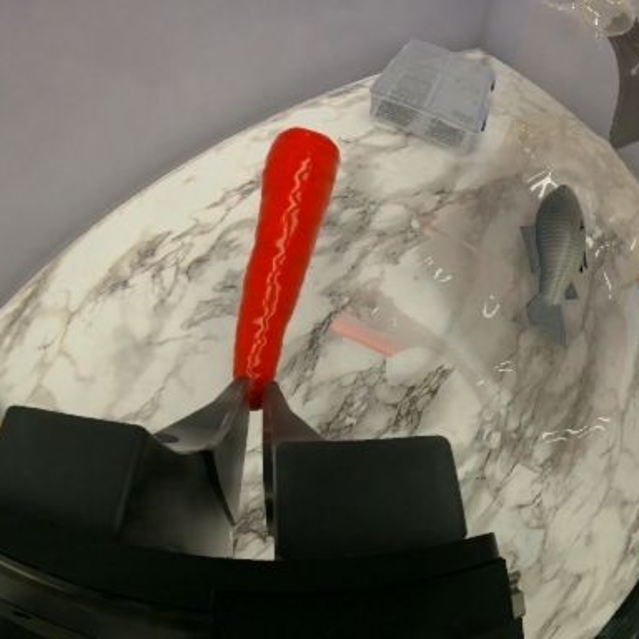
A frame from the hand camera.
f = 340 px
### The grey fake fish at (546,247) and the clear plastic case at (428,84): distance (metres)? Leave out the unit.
0.231

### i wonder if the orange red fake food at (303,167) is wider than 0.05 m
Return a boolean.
False

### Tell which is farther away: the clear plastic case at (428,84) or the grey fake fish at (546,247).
clear plastic case

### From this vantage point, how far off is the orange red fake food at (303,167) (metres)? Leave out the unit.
0.157

